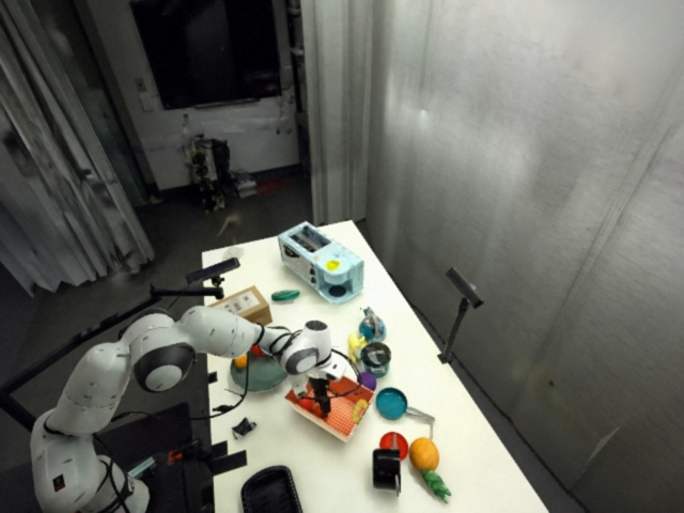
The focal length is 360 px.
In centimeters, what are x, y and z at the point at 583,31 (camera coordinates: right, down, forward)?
(72.7, -67.8, 107.3)

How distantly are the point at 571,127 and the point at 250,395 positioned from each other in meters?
1.463

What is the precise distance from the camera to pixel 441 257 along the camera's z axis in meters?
2.141

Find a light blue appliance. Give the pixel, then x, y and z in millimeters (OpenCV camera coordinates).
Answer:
[307, 262], at (-162, 27, 1660)

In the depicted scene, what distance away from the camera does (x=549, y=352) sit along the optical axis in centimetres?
155.4

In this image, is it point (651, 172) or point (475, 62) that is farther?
point (475, 62)

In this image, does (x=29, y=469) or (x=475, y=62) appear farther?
(x=475, y=62)

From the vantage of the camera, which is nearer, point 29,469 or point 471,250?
point 29,469

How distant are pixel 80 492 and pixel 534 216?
161.3 centimetres

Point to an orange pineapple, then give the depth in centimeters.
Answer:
(429, 453), 107.3 centimeters

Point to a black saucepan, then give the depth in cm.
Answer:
(384,471), 101.9 cm

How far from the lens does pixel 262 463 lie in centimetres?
114.1

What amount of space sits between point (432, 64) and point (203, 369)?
2.220 meters

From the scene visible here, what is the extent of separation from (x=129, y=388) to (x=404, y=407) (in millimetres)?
1839

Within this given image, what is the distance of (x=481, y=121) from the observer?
1556mm

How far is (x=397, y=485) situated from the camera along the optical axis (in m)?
0.993

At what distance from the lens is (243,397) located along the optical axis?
1.005 metres

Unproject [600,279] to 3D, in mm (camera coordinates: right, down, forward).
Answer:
(901, 80, 1242)

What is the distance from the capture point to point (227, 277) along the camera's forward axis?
1856mm

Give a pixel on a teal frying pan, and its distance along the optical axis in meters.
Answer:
(391,410), 1.262 meters

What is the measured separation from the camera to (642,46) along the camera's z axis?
949 mm
